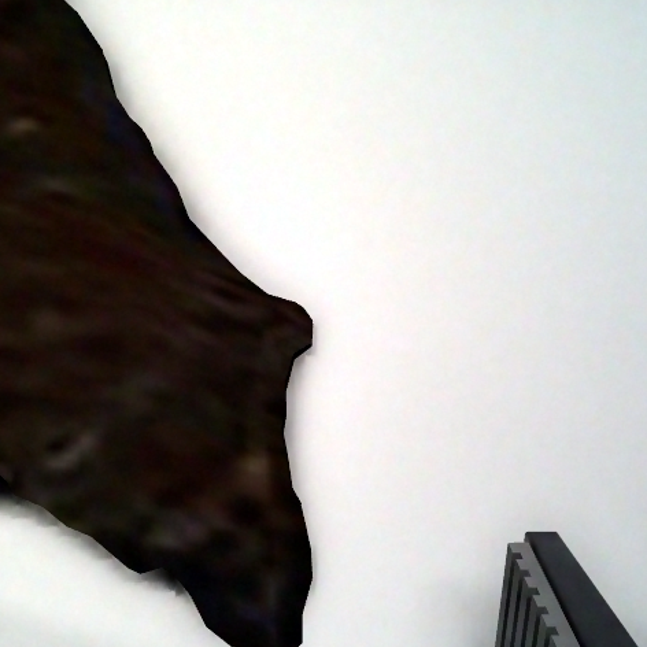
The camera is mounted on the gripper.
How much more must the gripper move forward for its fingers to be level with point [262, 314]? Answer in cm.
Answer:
~4.8 centimeters
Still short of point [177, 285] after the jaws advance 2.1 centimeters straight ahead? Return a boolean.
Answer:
True
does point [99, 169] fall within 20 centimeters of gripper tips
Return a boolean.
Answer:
True
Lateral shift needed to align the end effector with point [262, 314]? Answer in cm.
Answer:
Right: 0.6 centimeters
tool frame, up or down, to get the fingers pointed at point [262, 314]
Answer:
Up
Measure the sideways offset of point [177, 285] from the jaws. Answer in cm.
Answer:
Left: 1.0 centimeters
